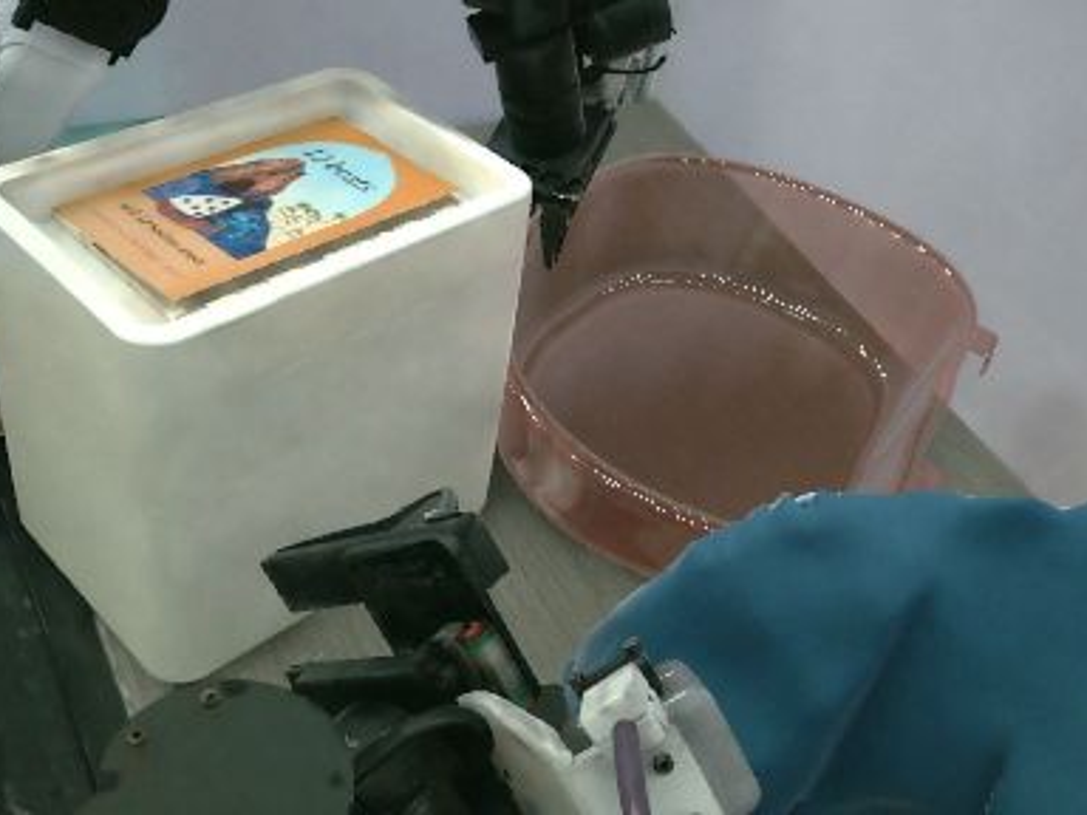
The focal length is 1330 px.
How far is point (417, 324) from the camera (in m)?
0.779
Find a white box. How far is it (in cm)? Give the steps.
Position in the image: (281, 431)
Endpoints: (8, 450), (517, 297)
Apparent span = √((517 − 8)² + (450 − 297)²) = 531 px
Real span ≈ 32.6 cm
Depth = focal length × real span / apparent span = 1330 × 32.6 / 531 = 81.7 cm
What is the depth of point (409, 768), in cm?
38.9
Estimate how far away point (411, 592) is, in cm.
40.5
